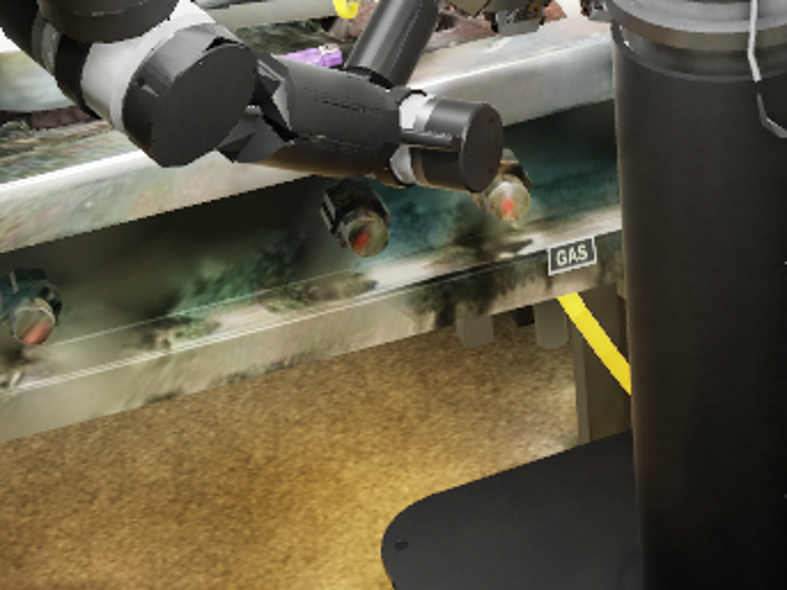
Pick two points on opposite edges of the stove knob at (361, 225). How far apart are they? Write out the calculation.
Real size ≈ 7.7 cm
Edge pixels: (338, 183), (377, 254)
Size in the image = √((377 − 338)² + (254 − 183)²) = 81 px
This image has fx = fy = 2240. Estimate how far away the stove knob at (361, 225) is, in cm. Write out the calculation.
Depth = focal length × real size / size in the image = 2240 × 7.7 / 81 = 212.9 cm
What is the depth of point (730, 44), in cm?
150.6
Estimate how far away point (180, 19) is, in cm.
145.3
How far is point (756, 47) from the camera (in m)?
1.507
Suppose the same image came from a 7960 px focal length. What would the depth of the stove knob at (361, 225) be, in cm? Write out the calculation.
Depth = focal length × real size / size in the image = 7960 × 7.7 / 81 = 756.7 cm
